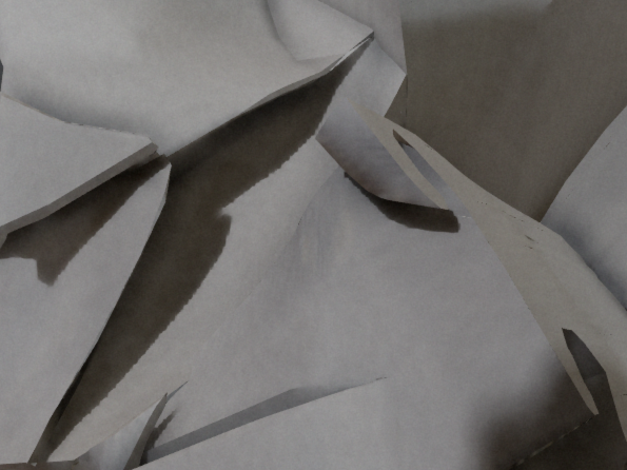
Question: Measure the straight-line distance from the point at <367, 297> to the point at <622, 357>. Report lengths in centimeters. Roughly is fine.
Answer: 3 centimeters

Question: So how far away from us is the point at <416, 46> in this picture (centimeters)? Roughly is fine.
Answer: 12 centimeters

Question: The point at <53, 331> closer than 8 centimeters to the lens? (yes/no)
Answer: no

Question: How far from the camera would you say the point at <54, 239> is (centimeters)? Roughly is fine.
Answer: 12 centimeters

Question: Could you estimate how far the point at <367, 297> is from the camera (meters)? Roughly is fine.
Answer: 0.10 meters

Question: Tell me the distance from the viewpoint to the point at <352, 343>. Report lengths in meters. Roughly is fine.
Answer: 0.10 meters

